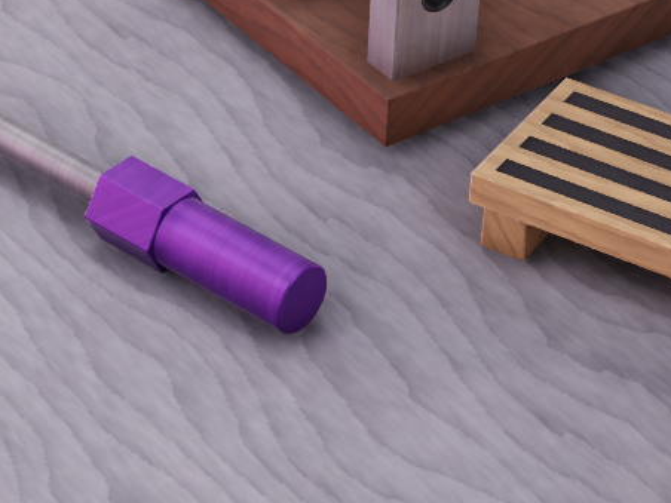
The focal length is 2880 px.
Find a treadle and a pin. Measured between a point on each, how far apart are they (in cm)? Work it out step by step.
Treadle: pixel (637, 166), depth ≈ 46.6 cm
Pin: pixel (146, 195), depth ≈ 45.7 cm
Gap in the image plane ≈ 7.9 cm
Depth gap = 46.6 - 45.7 = 0.9 cm
Distance = sqrt(gap in the image plane^2 + depth gap^2) = sqrt(7.9^2 + 0.9^2) = 8.0 cm
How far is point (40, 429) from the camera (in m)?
0.431
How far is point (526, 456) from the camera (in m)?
0.432
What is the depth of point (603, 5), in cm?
51.1
